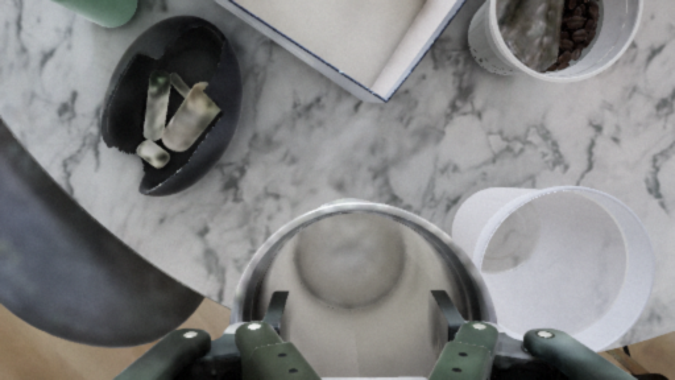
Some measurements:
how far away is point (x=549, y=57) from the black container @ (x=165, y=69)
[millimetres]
309

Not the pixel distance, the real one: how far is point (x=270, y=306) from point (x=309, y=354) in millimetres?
67

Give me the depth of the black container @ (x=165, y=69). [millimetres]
437

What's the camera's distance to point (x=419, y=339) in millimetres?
235

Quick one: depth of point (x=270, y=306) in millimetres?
182

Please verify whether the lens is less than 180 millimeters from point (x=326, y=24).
No.

